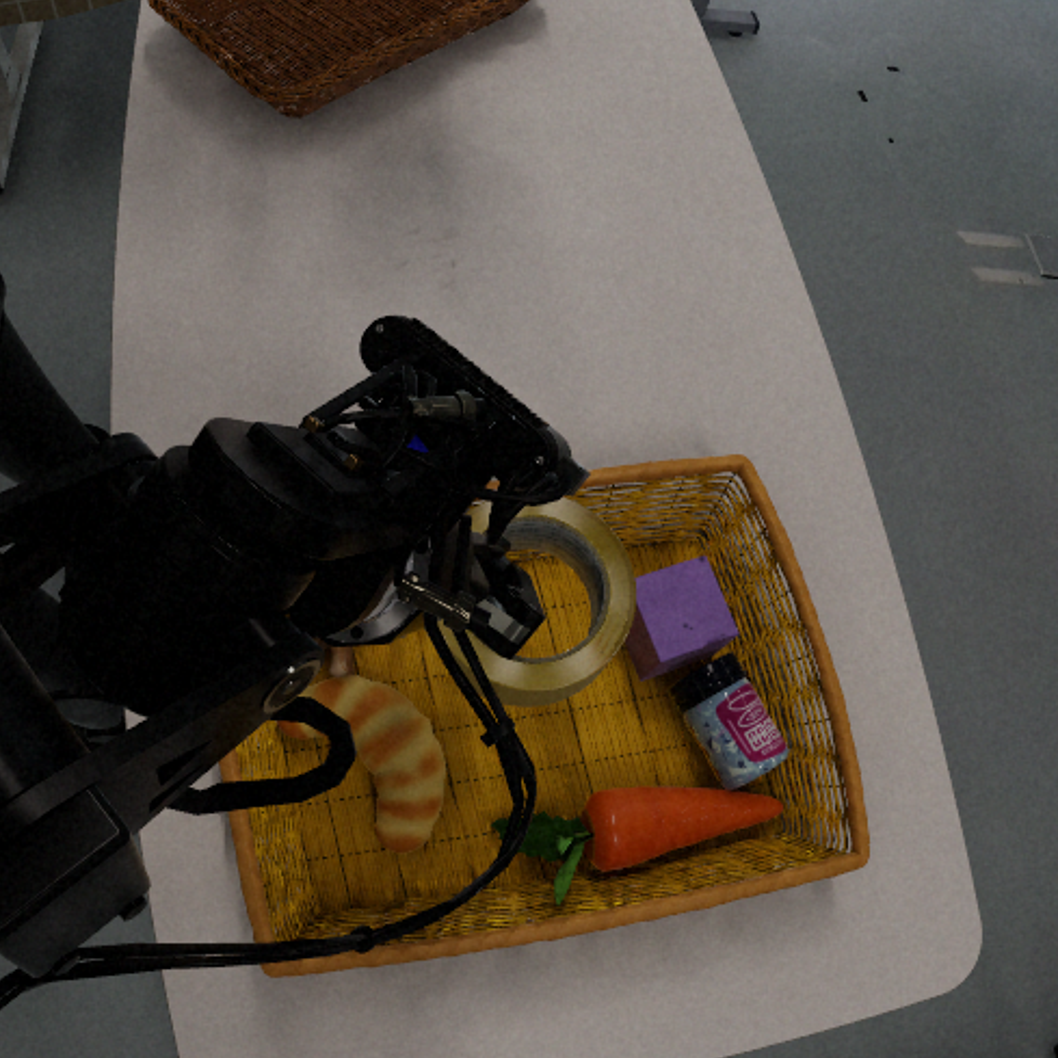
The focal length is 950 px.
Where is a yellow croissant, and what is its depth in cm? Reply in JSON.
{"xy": [375, 723], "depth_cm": 58.0}
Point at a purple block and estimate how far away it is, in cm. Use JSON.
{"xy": [660, 639], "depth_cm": 60.7}
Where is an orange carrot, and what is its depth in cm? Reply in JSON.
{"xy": [658, 829], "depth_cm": 58.5}
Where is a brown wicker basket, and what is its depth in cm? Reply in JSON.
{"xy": [412, 14], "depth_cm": 80.7}
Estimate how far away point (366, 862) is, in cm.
59.5
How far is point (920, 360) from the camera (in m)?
1.725
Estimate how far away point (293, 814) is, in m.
0.586
